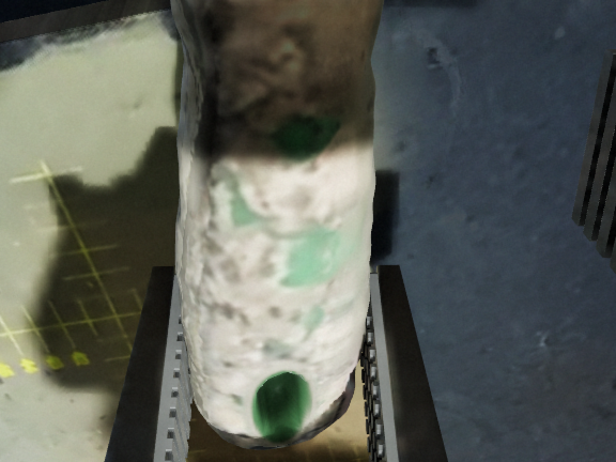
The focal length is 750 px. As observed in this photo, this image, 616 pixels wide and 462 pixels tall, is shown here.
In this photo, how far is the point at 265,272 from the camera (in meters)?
0.132

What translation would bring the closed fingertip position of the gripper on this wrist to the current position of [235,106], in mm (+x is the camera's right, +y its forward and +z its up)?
(-4, 12, 2)

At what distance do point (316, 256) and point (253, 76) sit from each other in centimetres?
3.5

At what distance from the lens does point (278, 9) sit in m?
0.108

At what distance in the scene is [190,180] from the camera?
0.413 ft

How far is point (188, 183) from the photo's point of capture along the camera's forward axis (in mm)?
127

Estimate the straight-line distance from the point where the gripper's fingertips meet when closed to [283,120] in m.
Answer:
0.015

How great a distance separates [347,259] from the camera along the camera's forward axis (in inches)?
5.40

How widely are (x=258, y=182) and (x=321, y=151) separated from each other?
0.45 inches

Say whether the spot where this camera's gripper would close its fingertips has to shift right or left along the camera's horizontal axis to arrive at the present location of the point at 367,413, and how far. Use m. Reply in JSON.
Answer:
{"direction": "right", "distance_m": 0.020}

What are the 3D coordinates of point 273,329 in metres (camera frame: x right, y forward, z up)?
(-0.006, 0.140, -0.018)

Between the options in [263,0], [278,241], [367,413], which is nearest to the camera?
[263,0]

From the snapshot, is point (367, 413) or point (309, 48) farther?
point (367, 413)

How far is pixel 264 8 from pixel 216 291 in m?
0.052

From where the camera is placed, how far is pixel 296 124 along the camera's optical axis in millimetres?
119

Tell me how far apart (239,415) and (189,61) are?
7.6 centimetres

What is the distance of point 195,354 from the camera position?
14.9cm

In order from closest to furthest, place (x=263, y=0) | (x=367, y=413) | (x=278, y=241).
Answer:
1. (x=263, y=0)
2. (x=278, y=241)
3. (x=367, y=413)

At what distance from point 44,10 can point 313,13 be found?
2.885 feet

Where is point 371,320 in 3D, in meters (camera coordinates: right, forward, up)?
(0.013, 0.155, -0.018)

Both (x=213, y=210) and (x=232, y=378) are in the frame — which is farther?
(x=232, y=378)

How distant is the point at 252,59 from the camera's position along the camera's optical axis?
0.112 meters

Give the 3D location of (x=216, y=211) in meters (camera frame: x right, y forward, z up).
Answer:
(-0.015, 0.127, 0.003)

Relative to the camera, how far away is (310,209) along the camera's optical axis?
127 mm
